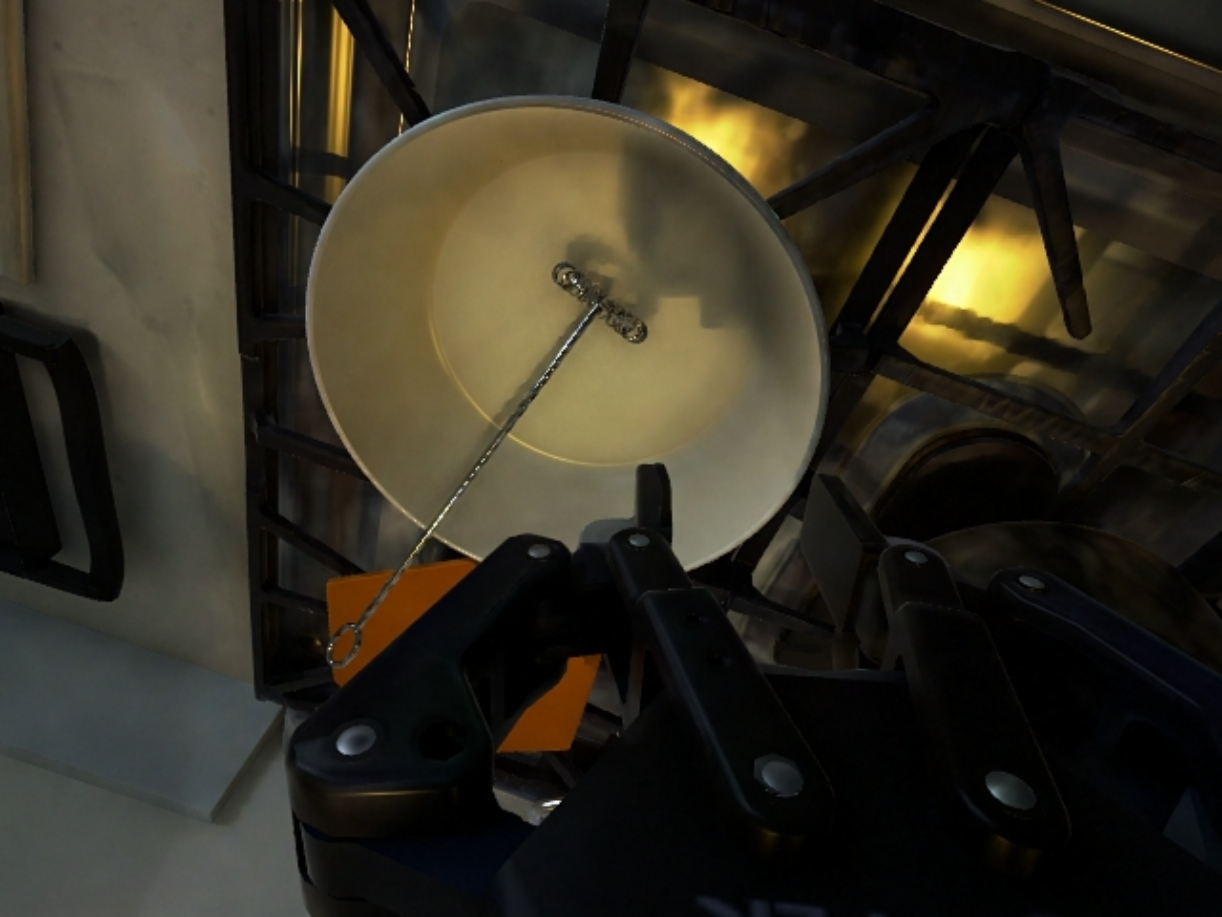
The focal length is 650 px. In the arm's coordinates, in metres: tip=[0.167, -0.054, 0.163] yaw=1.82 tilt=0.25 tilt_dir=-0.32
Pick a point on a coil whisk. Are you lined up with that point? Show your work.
Coil whisk: at (401, 568)
Where the gripper would land: (736, 338)
Offset right in the picture ≈ -0.121 m
Offset up in the picture ≈ -0.087 m
Picture right, in the arm's axes = (cos(yaw), sin(yaw)) = (cos(1.82), sin(1.82)) = (-0.247, 0.969)
Picture up, in the arm's axes = (-sin(yaw), cos(yaw)) = (-0.969, -0.247)
Move = offset right × picture right + offset up × picture up = -0.121 × (-0.247, 0.969) + (-0.087) × (-0.969, -0.247) = (0.114, -0.096) m
Target = tip + move = (0.167, -0.054) + (0.114, -0.096) = (0.281, -0.150) m
Length of the move = √(0.114² + (-0.096)²) = 0.149 m
Lined up (within 0.02 m)? 0.149 ≥ 0.02, so no
